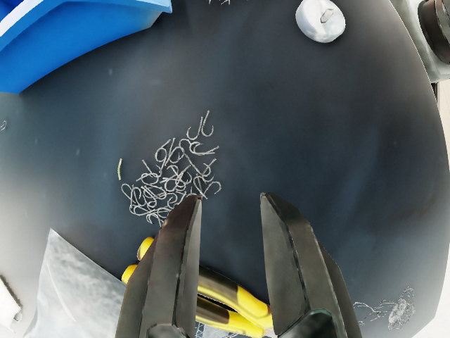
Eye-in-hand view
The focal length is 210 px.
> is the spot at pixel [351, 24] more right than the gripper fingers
Yep.
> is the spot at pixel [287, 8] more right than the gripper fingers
Yep.
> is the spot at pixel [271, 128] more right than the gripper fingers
Yep.
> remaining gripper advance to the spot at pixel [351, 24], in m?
0.104 m.
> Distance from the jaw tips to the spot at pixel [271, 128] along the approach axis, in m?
0.066 m.
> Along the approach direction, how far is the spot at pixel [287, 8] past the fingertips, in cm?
10.4 cm.
